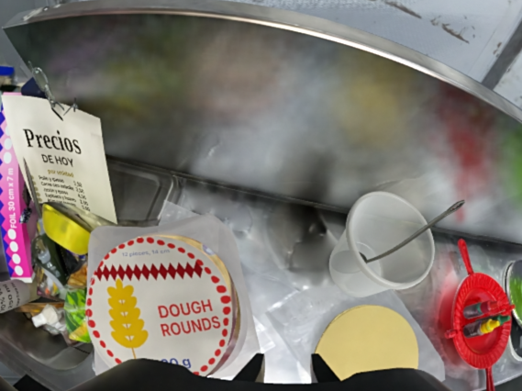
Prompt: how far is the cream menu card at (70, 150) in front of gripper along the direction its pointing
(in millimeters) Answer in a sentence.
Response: The forward offset of the cream menu card at (70, 150) from the gripper's fingertips along the gripper's axis is 153 mm.

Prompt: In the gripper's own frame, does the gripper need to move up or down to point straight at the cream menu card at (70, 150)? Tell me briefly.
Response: The gripper should go up.

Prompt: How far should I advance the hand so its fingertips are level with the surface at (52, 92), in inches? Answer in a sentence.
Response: Along the tool axis, the surface at (52, 92) sits beyond the tool tip by 4.2 in.

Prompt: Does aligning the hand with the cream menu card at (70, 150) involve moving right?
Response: no

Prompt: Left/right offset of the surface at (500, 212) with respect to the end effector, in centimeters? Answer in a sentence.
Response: The side offset from the fingertips to the surface at (500, 212) works out to 33.4 cm right.

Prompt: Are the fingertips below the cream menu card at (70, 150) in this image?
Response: Yes.

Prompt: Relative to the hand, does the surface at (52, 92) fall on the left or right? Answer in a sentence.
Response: Horizontally, the surface at (52, 92) is offset from the gripper to the left.

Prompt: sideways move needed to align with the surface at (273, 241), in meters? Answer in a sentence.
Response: The TCP must translate sideways to align with the surface at (273, 241), by 0.024 m left.

